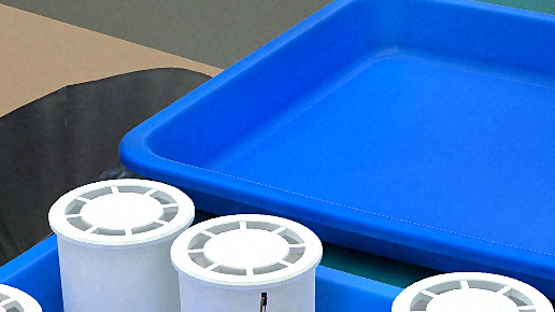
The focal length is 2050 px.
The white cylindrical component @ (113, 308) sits 31.2 in from the camera.
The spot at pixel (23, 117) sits 42.2 in from the camera.
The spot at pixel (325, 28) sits 41.9 in from the camera.
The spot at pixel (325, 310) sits 31.8 in from the camera.
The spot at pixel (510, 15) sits 42.0 in from the camera.
